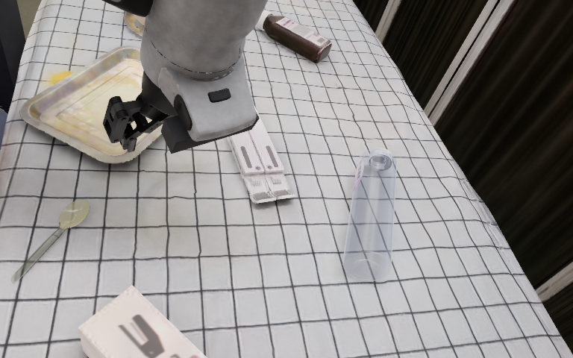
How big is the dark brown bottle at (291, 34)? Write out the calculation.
True span ~ 15.3 cm
Edges: (264, 20), (328, 54)
Span in the image = sqrt((328 - 264)**2 + (54 - 20)**2) = 72 px
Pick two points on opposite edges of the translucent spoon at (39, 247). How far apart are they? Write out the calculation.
True span ~ 11.7 cm
Edges: (12, 275), (87, 201)
Span in the image = sqrt((87 - 12)**2 + (275 - 201)**2) = 105 px
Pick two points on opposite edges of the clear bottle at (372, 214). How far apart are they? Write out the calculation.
True span ~ 5.9 cm
Edges: (350, 213), (393, 216)
Span in the image = sqrt((393 - 350)**2 + (216 - 213)**2) = 43 px
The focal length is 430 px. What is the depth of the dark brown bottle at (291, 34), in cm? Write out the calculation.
Distance from the camera = focal length * true span / span in the image = 430 * 15.3 / 72 = 91.4 cm
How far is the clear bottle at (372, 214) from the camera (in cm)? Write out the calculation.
Distance from the camera = focal length * true span / span in the image = 430 * 5.9 / 43 = 59.0 cm
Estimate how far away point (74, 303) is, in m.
0.470
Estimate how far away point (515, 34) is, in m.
1.000
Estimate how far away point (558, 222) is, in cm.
121.4
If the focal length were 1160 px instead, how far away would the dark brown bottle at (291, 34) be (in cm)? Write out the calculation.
Distance from the camera = focal length * true span / span in the image = 1160 * 15.3 / 72 = 246.5 cm
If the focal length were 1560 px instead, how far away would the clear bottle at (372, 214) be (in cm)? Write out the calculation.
Distance from the camera = focal length * true span / span in the image = 1560 * 5.9 / 43 = 214.0 cm
